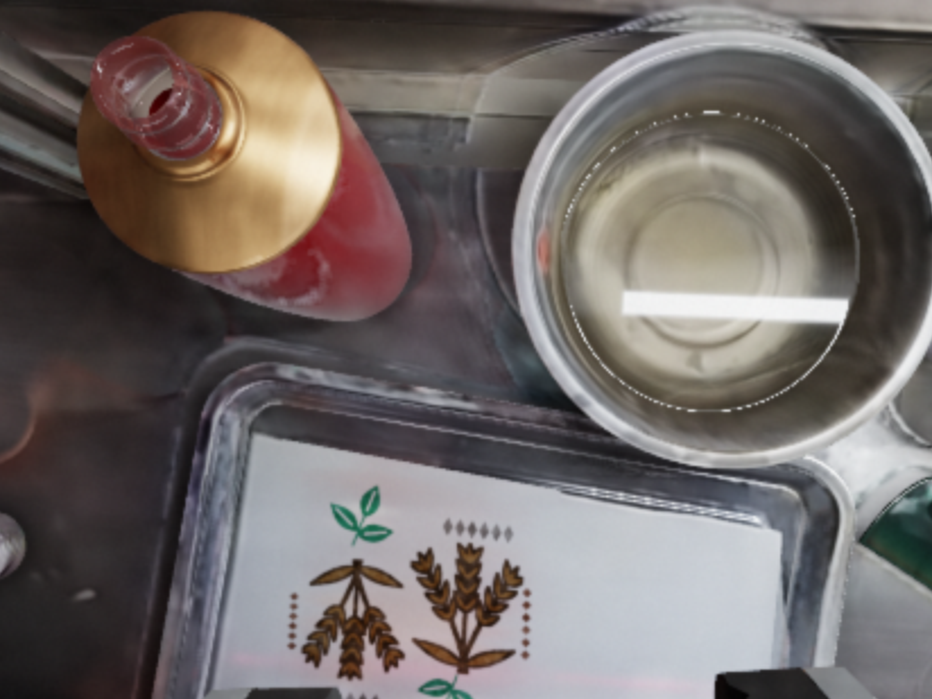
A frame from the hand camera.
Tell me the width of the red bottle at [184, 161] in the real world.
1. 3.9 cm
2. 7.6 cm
2
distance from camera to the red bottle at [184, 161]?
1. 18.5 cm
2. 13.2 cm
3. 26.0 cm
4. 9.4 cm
1
